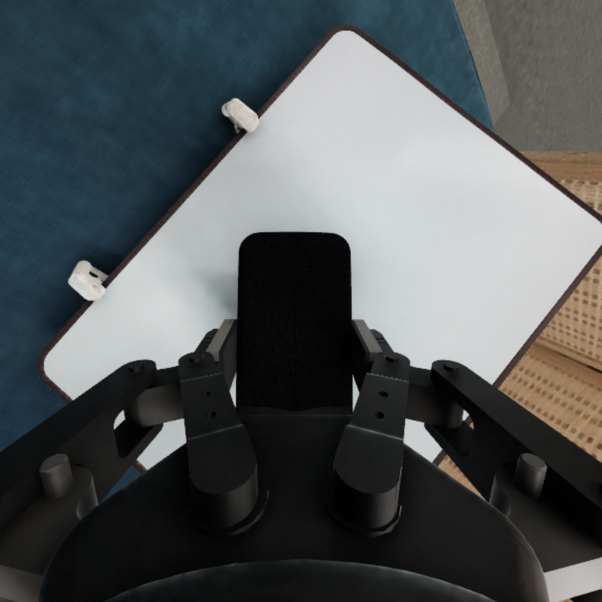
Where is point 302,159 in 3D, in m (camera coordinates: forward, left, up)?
(0.194, -0.001, 0.092)

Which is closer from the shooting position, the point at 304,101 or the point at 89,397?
the point at 89,397

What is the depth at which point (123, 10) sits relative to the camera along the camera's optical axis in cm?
16.6

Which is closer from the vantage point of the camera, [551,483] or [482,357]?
[551,483]

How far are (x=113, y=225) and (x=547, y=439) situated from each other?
0.243 meters

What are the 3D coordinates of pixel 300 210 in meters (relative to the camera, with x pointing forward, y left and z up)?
(0.193, 0.000, 0.058)

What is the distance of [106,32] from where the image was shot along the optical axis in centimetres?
16.6

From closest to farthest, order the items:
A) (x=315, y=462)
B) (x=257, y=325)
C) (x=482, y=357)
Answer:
(x=315, y=462)
(x=257, y=325)
(x=482, y=357)

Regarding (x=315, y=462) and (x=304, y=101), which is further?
(x=304, y=101)

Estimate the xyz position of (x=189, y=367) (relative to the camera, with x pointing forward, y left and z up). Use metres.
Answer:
(0.105, 0.038, -0.022)

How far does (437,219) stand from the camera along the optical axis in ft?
0.636

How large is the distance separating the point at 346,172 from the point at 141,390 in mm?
166

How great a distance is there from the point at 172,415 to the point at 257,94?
0.222 meters

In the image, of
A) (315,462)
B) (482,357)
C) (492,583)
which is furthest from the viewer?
(482,357)

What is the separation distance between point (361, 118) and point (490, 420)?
18.8 cm

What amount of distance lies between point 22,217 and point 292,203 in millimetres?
163

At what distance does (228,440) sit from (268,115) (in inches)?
7.82

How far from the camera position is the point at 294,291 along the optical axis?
5.70 inches

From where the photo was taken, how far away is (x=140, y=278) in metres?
0.190

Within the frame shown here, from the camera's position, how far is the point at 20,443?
0.072 meters

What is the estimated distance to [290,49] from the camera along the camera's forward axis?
8.58 inches

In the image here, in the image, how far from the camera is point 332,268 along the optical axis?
14.5 cm

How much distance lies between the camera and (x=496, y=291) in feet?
0.633
